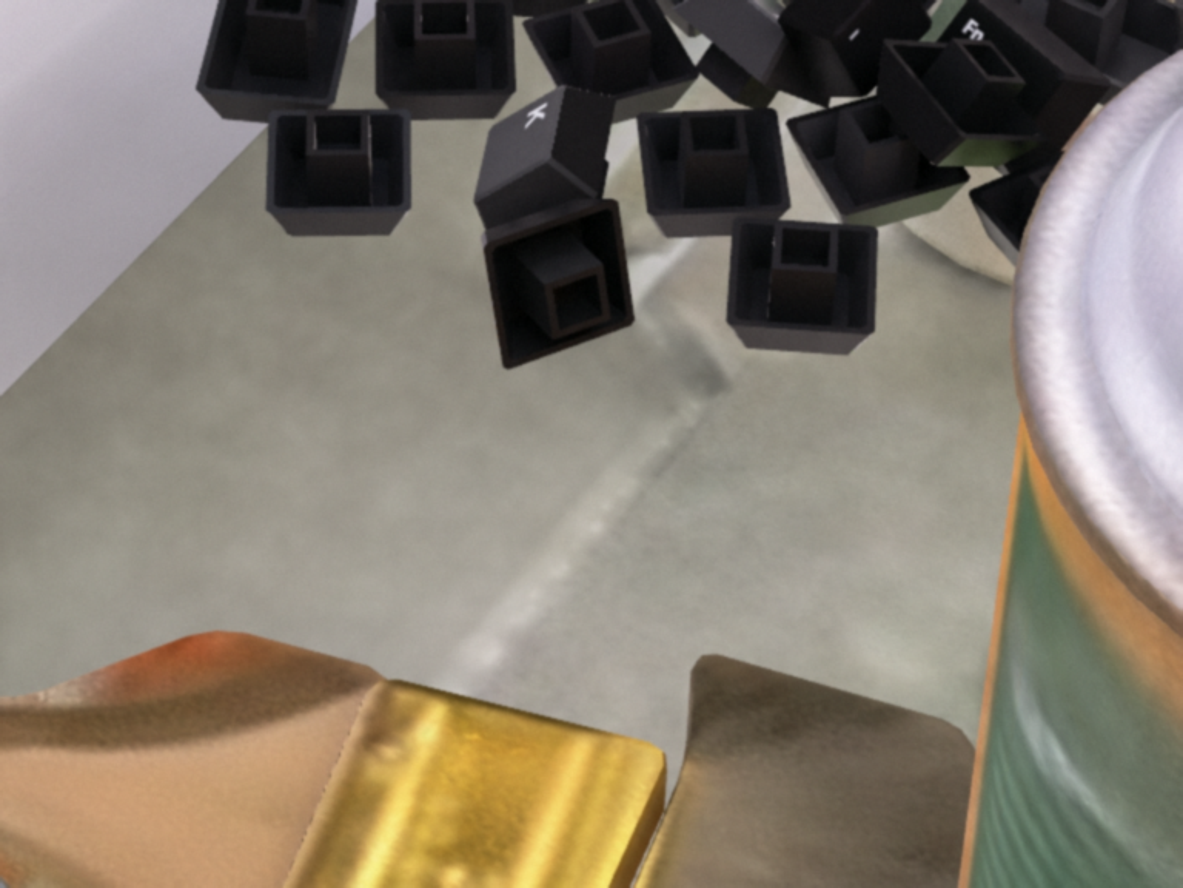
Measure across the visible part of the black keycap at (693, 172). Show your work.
Actual size ≈ 1.8 cm
Endpoints: (644, 178), (783, 163)
Size in the image = √((783 − 644)² + (178 − 163)²) = 140 px
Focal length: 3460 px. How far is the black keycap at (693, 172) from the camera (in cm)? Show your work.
Depth = focal length × actual size ÷ size in the image = 3460 × 1.8 ÷ 140 = 44.5 cm
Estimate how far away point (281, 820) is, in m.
0.371
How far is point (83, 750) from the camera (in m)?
0.376
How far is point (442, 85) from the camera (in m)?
0.447
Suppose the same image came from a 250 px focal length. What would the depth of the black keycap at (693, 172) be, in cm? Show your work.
Depth = focal length × actual size ÷ size in the image = 250 × 1.8 ÷ 140 = 3.2 cm
